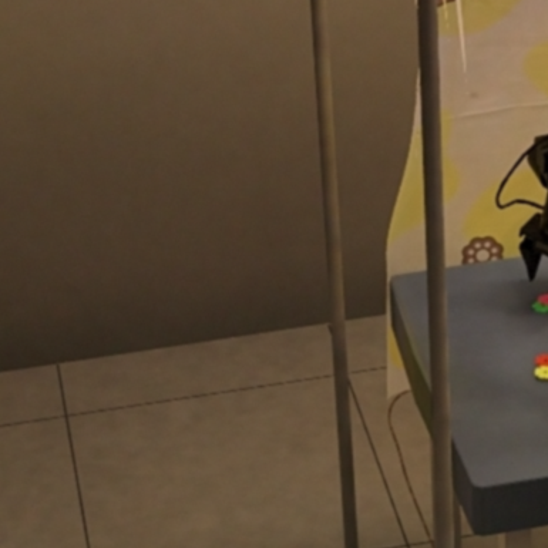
For this image, determine the depth of the spot at (x=366, y=64). I need it in centimetres.
Its depth is about 481 centimetres.
Estimate depth: the spot at (x=54, y=118). I need it in centimetres.
That's 475 centimetres.
What's the depth of the spot at (x=41, y=154) in this frame? I need it in centimetres.
478 centimetres from the camera.
